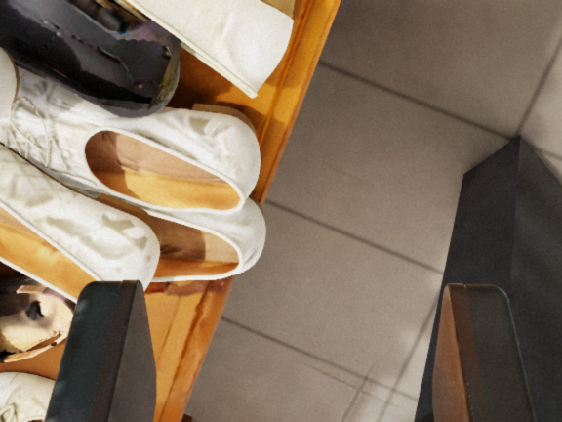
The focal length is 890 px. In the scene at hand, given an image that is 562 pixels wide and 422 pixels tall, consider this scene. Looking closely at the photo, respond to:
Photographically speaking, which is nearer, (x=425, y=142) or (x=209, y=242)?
(x=209, y=242)

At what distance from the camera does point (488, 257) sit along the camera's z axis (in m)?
1.072

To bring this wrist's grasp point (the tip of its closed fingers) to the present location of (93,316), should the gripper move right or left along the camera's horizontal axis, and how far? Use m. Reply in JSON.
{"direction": "left", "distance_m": 0.022}

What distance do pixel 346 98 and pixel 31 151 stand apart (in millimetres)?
857

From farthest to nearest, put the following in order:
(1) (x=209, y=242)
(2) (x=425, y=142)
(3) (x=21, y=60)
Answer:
(2) (x=425, y=142) > (1) (x=209, y=242) > (3) (x=21, y=60)

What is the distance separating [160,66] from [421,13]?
0.831 metres

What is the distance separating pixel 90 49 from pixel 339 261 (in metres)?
1.023

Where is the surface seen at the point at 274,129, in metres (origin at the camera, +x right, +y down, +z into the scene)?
(-0.005, -0.059, 0.650)

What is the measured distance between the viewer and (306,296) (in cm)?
161.3

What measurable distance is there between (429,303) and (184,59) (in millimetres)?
1010

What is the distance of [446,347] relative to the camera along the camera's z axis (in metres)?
0.102

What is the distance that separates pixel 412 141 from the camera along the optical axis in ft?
4.694

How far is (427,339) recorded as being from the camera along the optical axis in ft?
5.201

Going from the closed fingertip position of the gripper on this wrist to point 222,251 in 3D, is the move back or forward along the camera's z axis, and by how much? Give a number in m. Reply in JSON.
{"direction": "forward", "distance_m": 0.564}

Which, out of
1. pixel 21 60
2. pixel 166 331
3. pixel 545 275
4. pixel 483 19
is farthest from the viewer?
pixel 483 19

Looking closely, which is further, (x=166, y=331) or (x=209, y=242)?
(x=166, y=331)

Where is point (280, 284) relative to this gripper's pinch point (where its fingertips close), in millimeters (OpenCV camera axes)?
(-2, 119, 1506)

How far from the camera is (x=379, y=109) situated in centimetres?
142.3

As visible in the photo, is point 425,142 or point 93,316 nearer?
point 93,316

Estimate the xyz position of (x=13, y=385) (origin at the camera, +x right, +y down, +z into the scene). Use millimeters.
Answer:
(-235, 153, 790)

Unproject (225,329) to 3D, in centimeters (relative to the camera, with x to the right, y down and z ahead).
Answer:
(-10.4, 22.4, 169.3)

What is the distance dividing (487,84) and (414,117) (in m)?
0.126

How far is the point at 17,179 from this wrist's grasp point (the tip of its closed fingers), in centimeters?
53.5

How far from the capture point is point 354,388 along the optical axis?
1674 millimetres

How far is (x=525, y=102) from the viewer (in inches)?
53.34

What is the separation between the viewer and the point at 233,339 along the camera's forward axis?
1.698m

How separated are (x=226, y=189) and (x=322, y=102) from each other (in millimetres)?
820
